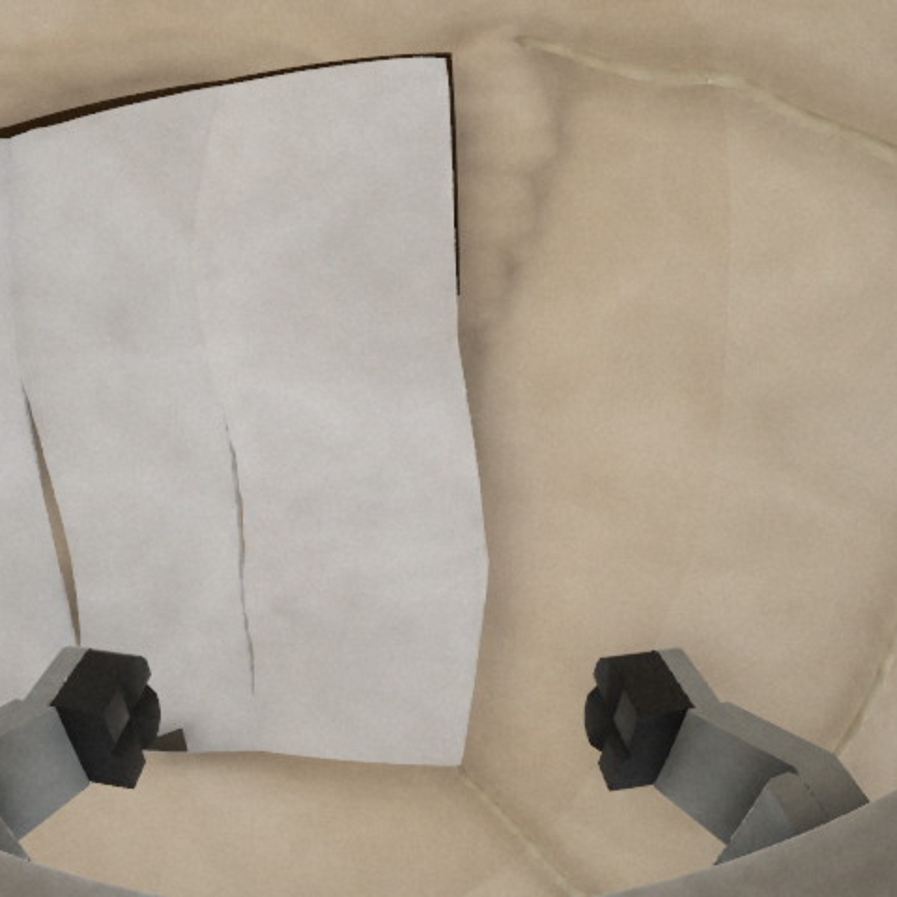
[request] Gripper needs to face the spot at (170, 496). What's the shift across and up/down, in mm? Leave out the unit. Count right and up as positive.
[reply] -56, 9
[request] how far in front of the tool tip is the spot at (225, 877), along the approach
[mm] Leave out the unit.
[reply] 7
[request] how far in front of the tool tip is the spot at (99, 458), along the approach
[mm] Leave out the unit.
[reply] 64
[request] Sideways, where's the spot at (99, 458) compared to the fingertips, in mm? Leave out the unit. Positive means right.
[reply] -77
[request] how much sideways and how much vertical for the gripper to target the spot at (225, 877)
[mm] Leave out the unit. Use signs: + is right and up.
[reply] -42, -87
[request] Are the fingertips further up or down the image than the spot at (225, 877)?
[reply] up
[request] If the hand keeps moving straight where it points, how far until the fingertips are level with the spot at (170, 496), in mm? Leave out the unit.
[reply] 64
